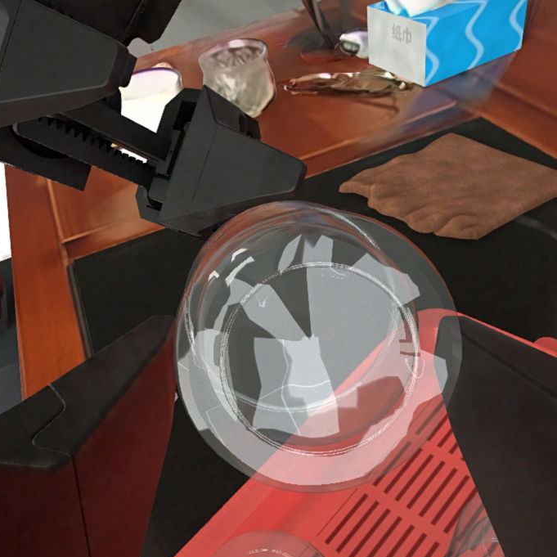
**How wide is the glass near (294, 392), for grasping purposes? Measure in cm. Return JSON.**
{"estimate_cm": 4.5}

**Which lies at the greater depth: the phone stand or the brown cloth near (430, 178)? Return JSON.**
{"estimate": "phone stand"}

